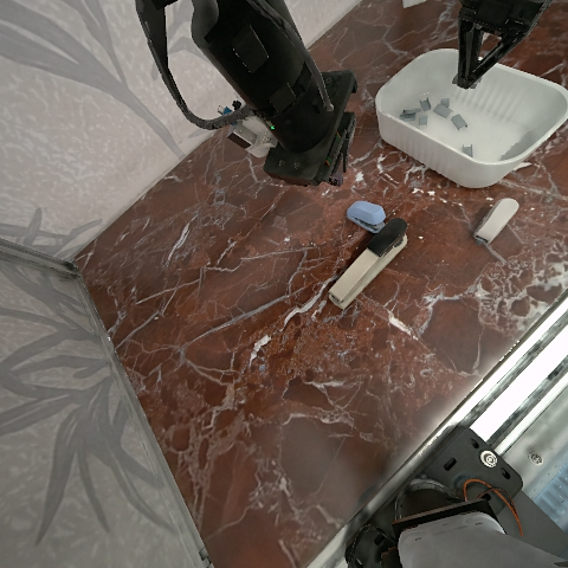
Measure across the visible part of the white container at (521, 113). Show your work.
Real span: about 24.9 cm
Opposite edges: (381, 88), (539, 145)
Apparent span = sqrt((539 - 381)^2 + (145 - 88)^2) = 168 px
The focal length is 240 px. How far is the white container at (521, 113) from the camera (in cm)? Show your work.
Distance = focal length * real span / apparent span = 240 * 24.9 / 168 = 35.6 cm
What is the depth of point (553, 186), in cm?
35.4
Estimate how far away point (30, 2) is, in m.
0.341
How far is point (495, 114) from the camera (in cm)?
40.2
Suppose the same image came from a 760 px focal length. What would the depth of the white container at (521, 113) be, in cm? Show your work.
Distance = focal length * real span / apparent span = 760 * 24.9 / 168 = 112.6 cm
